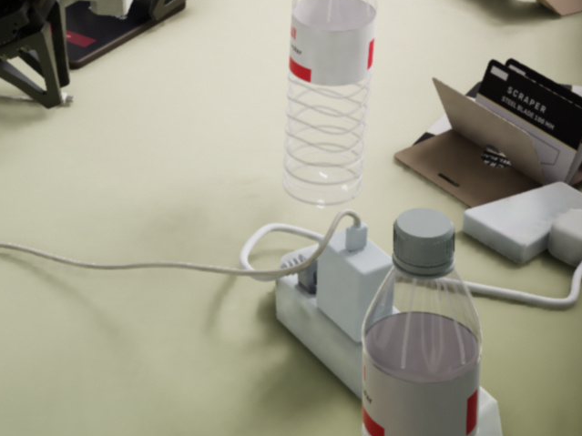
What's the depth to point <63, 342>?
Approx. 1.089 m.
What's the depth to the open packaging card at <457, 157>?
Approx. 1.303 m.
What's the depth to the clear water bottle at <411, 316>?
Approx. 0.812 m.
